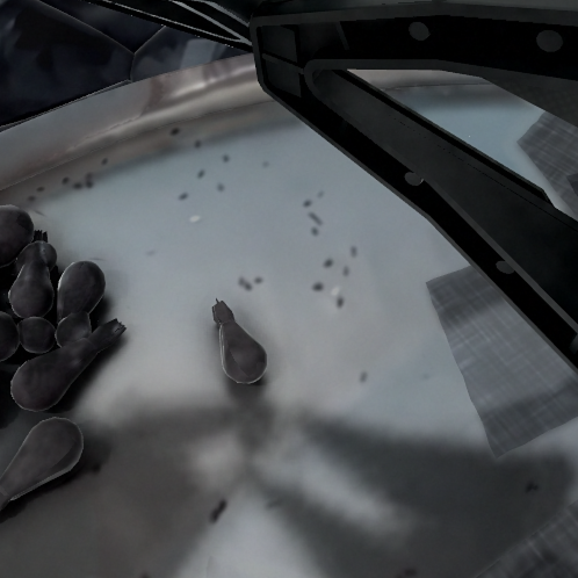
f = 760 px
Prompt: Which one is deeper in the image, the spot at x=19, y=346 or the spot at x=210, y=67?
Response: the spot at x=210, y=67

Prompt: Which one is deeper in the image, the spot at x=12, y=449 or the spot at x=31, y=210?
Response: the spot at x=31, y=210

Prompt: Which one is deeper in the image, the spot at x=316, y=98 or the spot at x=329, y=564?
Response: the spot at x=329, y=564

